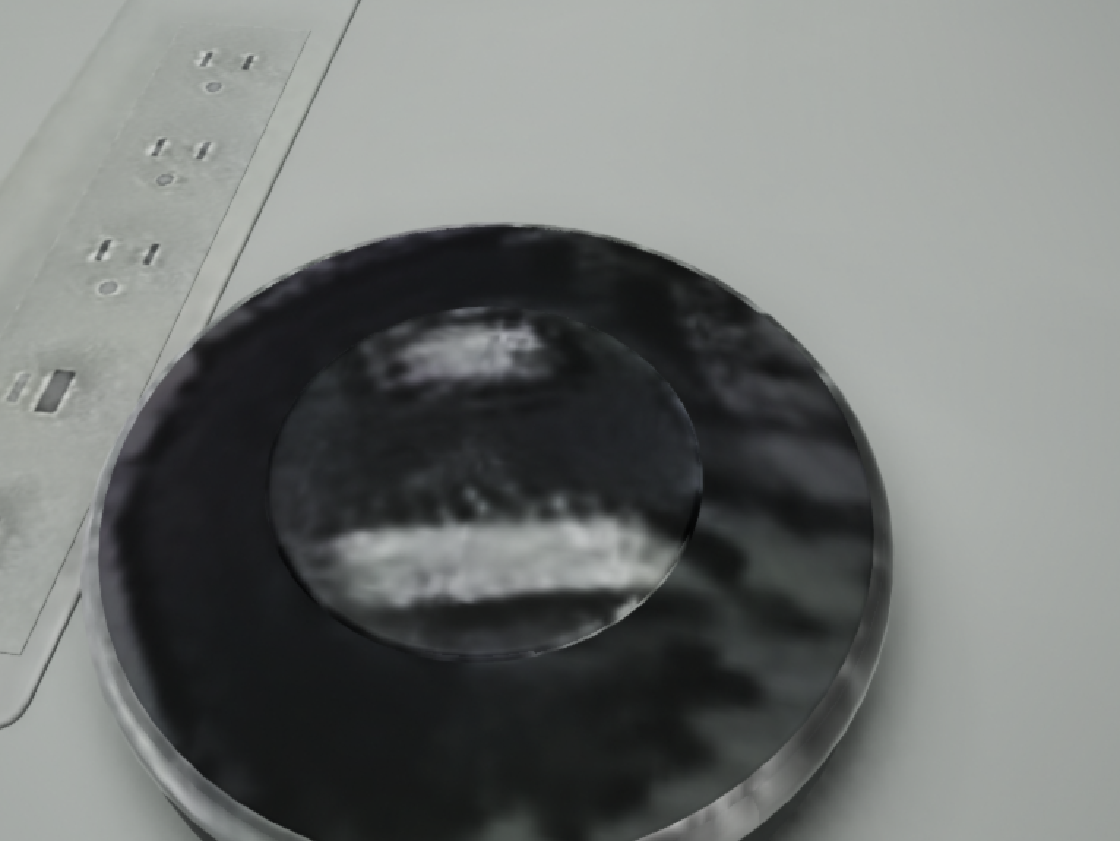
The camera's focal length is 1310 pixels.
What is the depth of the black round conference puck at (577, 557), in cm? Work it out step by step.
Real size: about 13.2 cm
Edges: (82, 557), (893, 557)
Size in pixels = 893 - 82 = 811 px
Depth = focal length * real size / size in pixels = 1310 * 13.2 / 811 = 21.3 cm
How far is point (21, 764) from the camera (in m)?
0.22
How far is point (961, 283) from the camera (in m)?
0.29
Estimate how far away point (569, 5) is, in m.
0.38
